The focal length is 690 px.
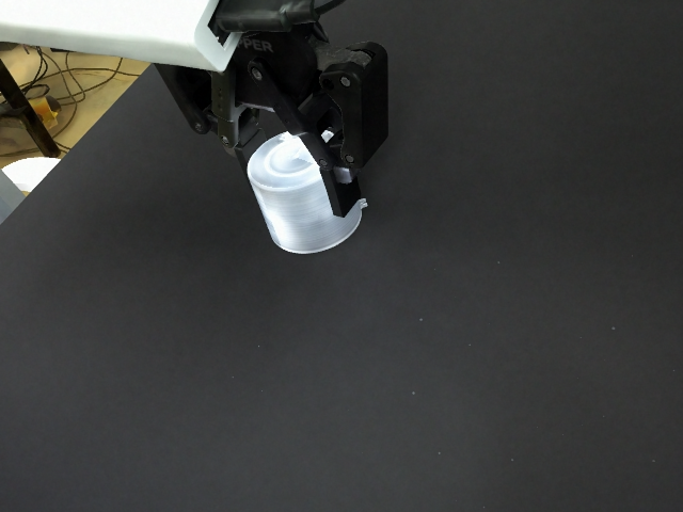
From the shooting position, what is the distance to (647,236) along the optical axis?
37.1cm

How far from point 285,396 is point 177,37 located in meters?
0.19

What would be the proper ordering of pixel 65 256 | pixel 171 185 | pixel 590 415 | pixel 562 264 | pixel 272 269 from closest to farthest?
pixel 590 415
pixel 562 264
pixel 272 269
pixel 65 256
pixel 171 185

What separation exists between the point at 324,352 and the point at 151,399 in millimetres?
95

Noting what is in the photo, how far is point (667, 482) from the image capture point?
0.28 m

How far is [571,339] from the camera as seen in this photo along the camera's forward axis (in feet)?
1.10

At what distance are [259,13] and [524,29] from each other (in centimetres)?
38.5

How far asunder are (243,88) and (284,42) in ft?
0.16

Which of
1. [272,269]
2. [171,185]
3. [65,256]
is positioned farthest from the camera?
[171,185]

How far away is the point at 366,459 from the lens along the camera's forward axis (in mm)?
314

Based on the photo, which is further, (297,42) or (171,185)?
(171,185)

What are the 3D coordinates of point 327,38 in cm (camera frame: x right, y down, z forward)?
(-0.7, -10.3, 33.0)

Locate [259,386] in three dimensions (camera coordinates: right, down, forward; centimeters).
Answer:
(-4.2, 6.7, 35.6)

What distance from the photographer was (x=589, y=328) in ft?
1.11

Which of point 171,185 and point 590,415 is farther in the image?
point 171,185

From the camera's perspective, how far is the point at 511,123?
1.524ft

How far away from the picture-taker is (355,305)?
381 millimetres

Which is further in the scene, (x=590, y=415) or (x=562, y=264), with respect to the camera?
(x=562, y=264)

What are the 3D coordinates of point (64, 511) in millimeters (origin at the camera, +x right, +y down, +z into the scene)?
(-132, 121, 329)

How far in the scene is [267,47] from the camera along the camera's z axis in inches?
12.99

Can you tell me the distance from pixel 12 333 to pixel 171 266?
104mm

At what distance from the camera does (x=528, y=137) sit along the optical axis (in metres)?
0.45

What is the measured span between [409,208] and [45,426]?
24.0 centimetres
